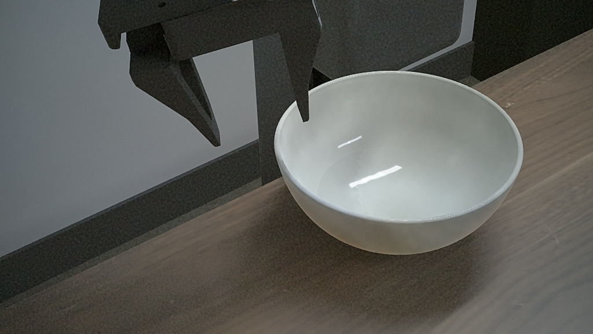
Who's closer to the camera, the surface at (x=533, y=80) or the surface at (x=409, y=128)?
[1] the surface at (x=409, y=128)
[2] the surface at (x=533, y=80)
1
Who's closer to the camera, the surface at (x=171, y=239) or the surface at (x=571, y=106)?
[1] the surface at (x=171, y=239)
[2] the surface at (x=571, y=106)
1
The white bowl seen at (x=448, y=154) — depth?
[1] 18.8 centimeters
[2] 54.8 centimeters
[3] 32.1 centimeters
2
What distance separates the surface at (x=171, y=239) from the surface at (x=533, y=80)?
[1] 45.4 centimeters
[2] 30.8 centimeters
2
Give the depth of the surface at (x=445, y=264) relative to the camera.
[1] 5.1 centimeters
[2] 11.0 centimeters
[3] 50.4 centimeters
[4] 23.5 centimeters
3
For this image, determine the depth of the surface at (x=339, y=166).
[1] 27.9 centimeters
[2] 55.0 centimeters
2
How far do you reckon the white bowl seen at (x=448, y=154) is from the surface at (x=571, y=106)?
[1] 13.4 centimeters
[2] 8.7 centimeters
1
